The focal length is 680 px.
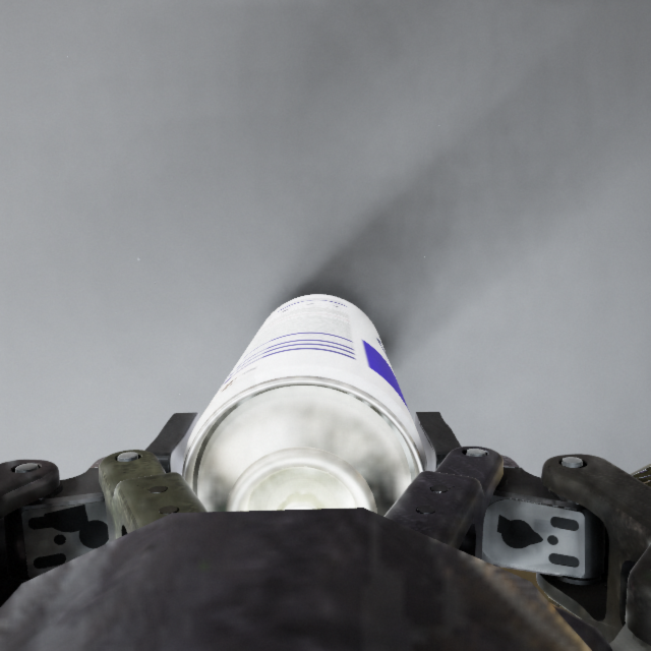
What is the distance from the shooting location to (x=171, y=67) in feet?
1.000

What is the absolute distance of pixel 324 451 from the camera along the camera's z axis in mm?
143

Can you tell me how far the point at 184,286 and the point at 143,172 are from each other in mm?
55

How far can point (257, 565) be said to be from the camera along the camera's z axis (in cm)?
4.9

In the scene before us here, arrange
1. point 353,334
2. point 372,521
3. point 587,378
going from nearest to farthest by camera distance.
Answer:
1. point 372,521
2. point 353,334
3. point 587,378

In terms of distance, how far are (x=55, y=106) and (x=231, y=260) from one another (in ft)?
0.344

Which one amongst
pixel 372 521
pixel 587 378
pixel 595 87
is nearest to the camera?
pixel 372 521

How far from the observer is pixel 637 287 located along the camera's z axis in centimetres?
32.0

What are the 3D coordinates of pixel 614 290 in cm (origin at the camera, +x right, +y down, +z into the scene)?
(13.7, -1.7, 32.1)

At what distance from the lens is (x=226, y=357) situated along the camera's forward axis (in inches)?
12.82

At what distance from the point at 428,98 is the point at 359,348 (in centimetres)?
15.8

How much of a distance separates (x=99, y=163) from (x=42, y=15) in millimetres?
68

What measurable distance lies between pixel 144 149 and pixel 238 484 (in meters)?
0.213

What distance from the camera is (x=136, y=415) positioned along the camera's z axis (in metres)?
0.330

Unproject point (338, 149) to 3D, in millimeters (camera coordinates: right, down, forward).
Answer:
(6, -81, 310)

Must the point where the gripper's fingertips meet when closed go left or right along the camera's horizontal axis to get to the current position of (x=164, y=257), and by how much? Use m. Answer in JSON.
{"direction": "left", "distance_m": 0.071}

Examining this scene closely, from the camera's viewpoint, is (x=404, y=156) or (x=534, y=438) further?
(x=534, y=438)

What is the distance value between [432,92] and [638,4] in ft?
0.320

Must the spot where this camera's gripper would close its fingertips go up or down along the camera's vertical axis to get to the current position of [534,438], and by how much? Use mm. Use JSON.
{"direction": "down", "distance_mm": 22}

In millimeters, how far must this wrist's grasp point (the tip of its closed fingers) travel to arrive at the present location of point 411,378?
143

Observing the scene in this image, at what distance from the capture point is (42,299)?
12.65 inches

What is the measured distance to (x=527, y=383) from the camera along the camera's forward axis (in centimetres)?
32.8

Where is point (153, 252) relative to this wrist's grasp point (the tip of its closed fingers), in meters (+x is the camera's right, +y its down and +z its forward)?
(-0.076, -0.068, 0.125)

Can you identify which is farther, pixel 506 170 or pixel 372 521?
pixel 506 170

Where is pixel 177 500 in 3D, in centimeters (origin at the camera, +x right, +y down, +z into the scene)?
(-2.4, 2.8, 10.9)

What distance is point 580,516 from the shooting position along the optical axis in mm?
130

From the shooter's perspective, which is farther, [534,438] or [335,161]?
[534,438]
